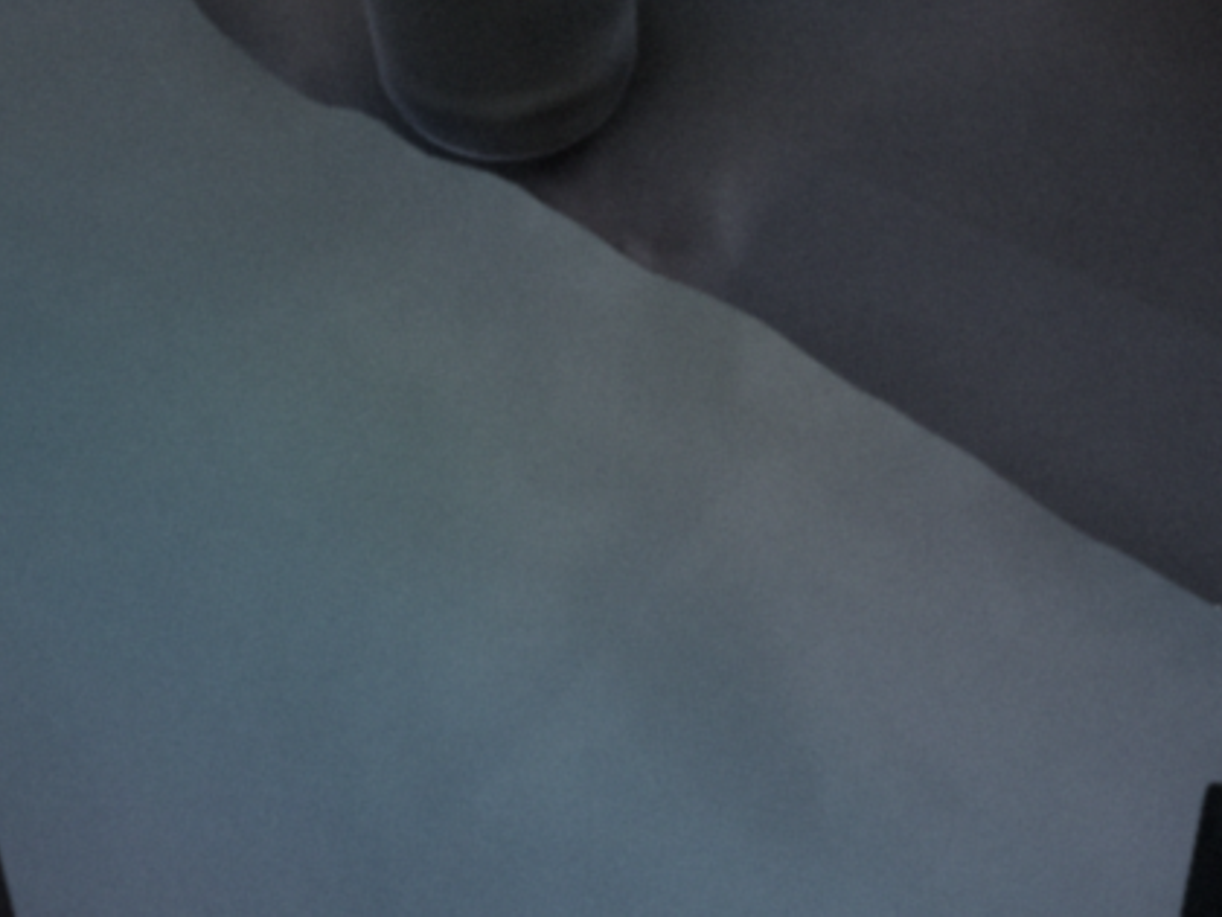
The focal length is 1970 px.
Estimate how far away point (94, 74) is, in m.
0.339
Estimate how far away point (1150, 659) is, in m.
0.253
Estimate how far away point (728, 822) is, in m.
0.217
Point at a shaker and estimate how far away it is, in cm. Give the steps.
Pixel: (478, 56)
Endpoints: (366, 14), (637, 14)
Size in the image = 637 - 366 = 271 px
Real size ≈ 5.1 cm
Depth = focal length * real size / size in the image = 1970 * 5.1 / 271 = 37.1 cm
